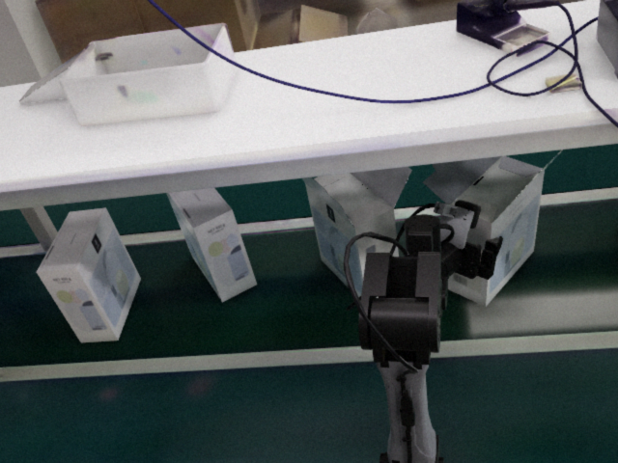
Of the white open container near (164, 74) and the white carton near (76, 282), which one is farther from the camera?
Answer: white carton
In terms of depth, which comes first from the camera: the point at (288, 388) or the point at (351, 154)?
Answer: point at (351, 154)
From this vantage point, how far off is the black soldering iron stand near (480, 20)? I need it in centimeters.
Answer: 109
In three-dimensional space, how far apart are the white carton near (76, 282) and the white open container near (164, 74)? I need it in centimeters.
Answer: 47
Tell me how far into the scene the point at (107, 176) sits, measured from the camera. I need it in centimeters.
Answer: 102
